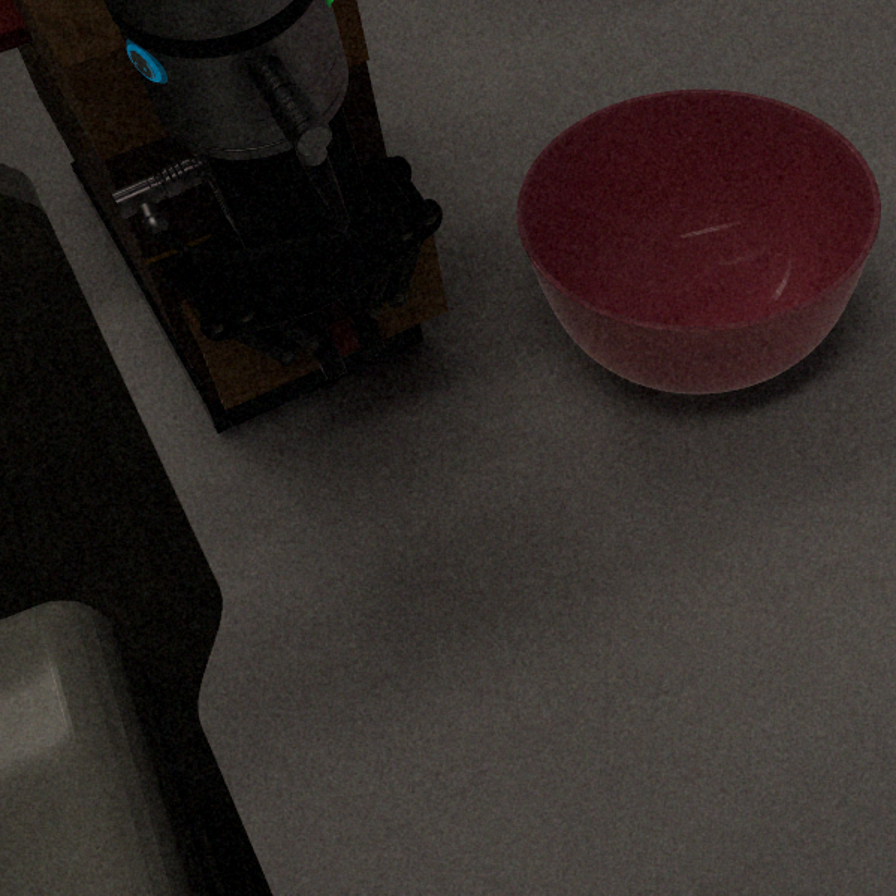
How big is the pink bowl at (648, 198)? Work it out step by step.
True size ≈ 14.9 cm
Edges: (553, 309), (862, 155)
Size in pixels = sqrt((862 - 553)^2 + (309 - 155)^2) = 345 px
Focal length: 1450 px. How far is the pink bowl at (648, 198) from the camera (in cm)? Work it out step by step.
Depth = focal length * true size / size in pixels = 1450 * 14.9 / 345 = 62.6 cm
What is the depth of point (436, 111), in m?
0.774
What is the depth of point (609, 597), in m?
0.568
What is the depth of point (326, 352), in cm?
53.3
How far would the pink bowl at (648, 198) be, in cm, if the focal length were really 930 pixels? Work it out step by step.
Depth = focal length * true size / size in pixels = 930 * 14.9 / 345 = 40.2 cm
